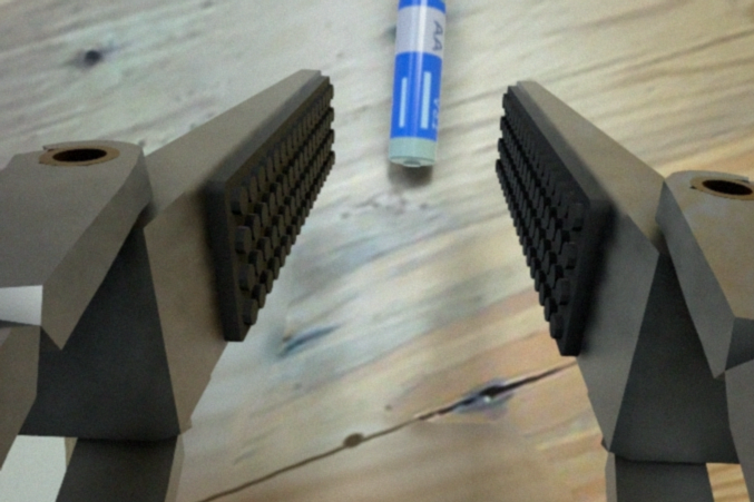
Distance the end effector must still advance to come level with the blue battery?

46 millimeters

Sideways distance, fingertips to point [426, 122]?

right: 2 millimeters

What is the forward (approach-axis) distance from the jaw tips to point [422, 37]?

45 millimeters

Gripper vs the blue battery in the camera picture: move up or move down to point straight at it?

up

